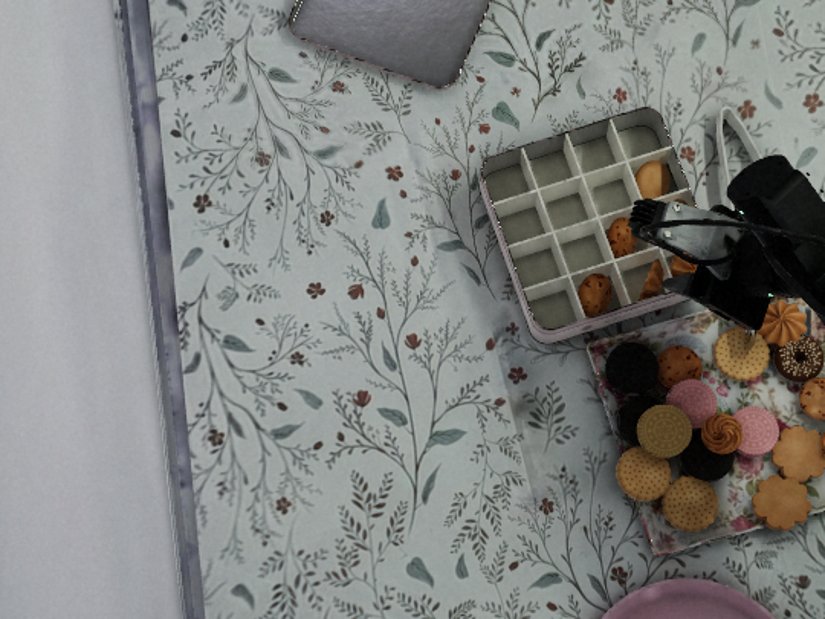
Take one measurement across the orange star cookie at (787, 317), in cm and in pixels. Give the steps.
True size ≈ 4.3 cm
Opposite edges: (775, 343), (794, 303)
Apparent size = √((794 − 775)² + (343 − 303)²) = 44 px
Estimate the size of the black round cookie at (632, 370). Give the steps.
True size ≈ 5.0 cm
Opposite edges: (612, 350), (650, 388)
Apparent size = √((650 − 612)² + (388 − 350)²) = 54 px
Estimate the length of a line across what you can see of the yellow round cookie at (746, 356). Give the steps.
True size ≈ 5.0 cm
Opposite edges: (715, 345), (766, 364)
Apparent size = √((766 − 715)² + (364 − 345)²) = 54 px
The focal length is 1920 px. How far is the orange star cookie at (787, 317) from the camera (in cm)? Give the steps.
Distance from the camera = focal length × true size ÷ apparent size = 1920 × 4.3 ÷ 44 = 187.6 cm
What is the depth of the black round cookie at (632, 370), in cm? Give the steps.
Distance from the camera = focal length × true size ÷ apparent size = 1920 × 5.0 ÷ 54 = 177.8 cm
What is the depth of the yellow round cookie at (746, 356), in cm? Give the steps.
Distance from the camera = focal length × true size ÷ apparent size = 1920 × 5.0 ÷ 54 = 177.8 cm
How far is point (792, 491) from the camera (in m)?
1.766
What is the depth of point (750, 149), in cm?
185.6
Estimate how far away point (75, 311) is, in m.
1.498
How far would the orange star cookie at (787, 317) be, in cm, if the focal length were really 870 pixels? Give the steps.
Distance from the camera = focal length × true size ÷ apparent size = 870 × 4.3 ÷ 44 = 85.0 cm
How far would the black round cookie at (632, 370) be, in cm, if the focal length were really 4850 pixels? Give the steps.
Distance from the camera = focal length × true size ÷ apparent size = 4850 × 5.0 ÷ 54 = 449.1 cm
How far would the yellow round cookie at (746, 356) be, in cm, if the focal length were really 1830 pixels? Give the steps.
Distance from the camera = focal length × true size ÷ apparent size = 1830 × 5.0 ÷ 54 = 169.4 cm
